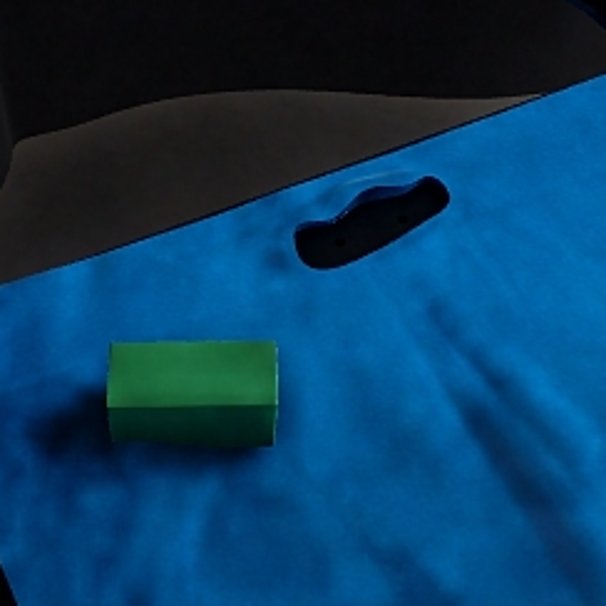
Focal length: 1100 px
Q1. How far from the camera would you say pixel x=507, y=264 is? Report lengths in inches. Use a full sentence.
A1. The z-distance from the camera to pixel x=507, y=264 is 18.0 inches.

Q2. How far from the camera would you say the green block at x=170, y=408 is? Report lengths in inches. Use a full sentence.
A2. The z-distance from the camera to the green block at x=170, y=408 is 14.7 inches.

Q3. How far from the camera would you say pixel x=189, y=381 is? Report lengths in inches. Use a full sentence.
A3. The z-distance from the camera to pixel x=189, y=381 is 15.0 inches.

Q4. How far from the camera would you say pixel x=416, y=271 is? Report lengths in inches. Use a full sentence.
A4. The z-distance from the camera to pixel x=416, y=271 is 17.8 inches.

Q5. How far from the camera would you say pixel x=40, y=463 is? Report lengths in inches. Use a full sentence.
A5. The z-distance from the camera to pixel x=40, y=463 is 15.0 inches.

Q6. How far from the camera would you say pixel x=16, y=294 is? Report lengths in inches. Use a full sentence.
A6. The z-distance from the camera to pixel x=16, y=294 is 17.0 inches.

Q7. How much distance separates the camera from pixel x=510, y=505? Report lengths in inches. Use a full sentence.
A7. Pixel x=510, y=505 sits 15.4 inches from the camera.

